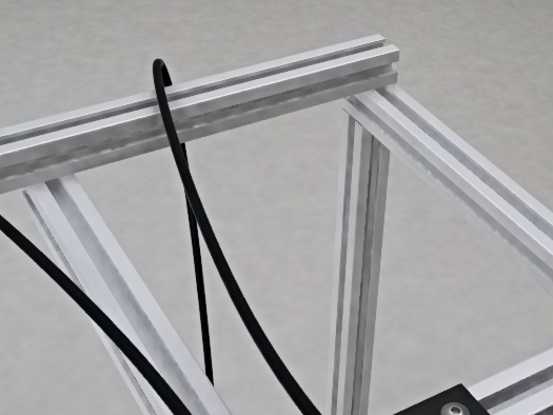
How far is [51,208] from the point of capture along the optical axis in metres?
0.442

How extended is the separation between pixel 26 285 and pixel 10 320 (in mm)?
65

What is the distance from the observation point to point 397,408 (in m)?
1.234

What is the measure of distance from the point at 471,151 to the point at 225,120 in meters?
0.116

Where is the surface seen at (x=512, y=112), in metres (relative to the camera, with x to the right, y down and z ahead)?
(0.406, -0.163, 1.752)

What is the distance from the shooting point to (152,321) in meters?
0.389

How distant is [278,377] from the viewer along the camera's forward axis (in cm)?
31.5

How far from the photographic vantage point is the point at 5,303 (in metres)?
1.372

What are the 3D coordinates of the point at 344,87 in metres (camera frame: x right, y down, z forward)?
(0.034, -0.059, 0.511)

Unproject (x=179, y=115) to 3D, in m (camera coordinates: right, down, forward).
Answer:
(-0.043, -0.042, 0.471)

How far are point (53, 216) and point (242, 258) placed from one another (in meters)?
1.009

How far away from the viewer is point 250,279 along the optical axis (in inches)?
55.51

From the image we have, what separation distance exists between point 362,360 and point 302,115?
1.120 m

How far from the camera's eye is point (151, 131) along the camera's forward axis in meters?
0.476

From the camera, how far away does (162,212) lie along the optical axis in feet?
5.001

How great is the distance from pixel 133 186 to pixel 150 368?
4.152 ft

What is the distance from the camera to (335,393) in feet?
2.206

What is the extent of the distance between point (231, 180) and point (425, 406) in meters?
1.270
